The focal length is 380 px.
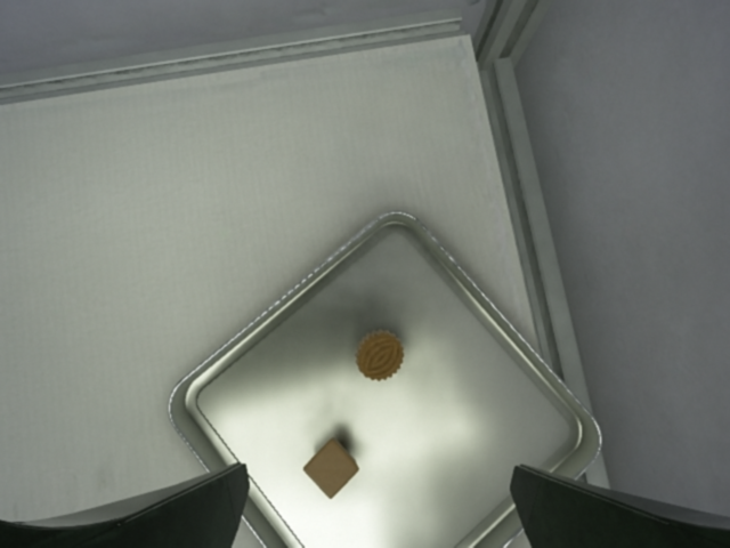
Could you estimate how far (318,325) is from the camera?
0.23 meters

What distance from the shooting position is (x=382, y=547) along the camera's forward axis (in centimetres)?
21.3

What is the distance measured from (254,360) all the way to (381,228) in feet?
0.36

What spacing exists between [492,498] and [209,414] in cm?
17.0

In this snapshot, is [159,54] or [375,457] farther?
[159,54]

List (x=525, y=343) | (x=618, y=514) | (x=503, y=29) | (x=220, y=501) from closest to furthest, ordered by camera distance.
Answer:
1. (x=618, y=514)
2. (x=220, y=501)
3. (x=525, y=343)
4. (x=503, y=29)

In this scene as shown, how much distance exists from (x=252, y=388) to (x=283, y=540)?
0.281 ft

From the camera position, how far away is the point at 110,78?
10.76 inches

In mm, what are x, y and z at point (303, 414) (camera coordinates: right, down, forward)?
(-36, 82, 222)

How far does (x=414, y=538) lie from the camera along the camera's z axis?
21.3 centimetres

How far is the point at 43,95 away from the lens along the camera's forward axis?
0.26m

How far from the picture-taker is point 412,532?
21.4cm

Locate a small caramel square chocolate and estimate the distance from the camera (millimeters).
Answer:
(330,467), 202 millimeters

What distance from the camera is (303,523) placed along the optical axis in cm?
21.4

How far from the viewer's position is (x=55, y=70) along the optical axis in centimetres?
26.6

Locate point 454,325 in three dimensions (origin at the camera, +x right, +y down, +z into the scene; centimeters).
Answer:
(5.4, 3.1, 22.9)

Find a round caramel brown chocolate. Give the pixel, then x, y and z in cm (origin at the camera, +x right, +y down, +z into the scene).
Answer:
(387, 351), at (1.2, 4.1, 20.4)

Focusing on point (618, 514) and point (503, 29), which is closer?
point (618, 514)

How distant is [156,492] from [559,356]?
0.840ft
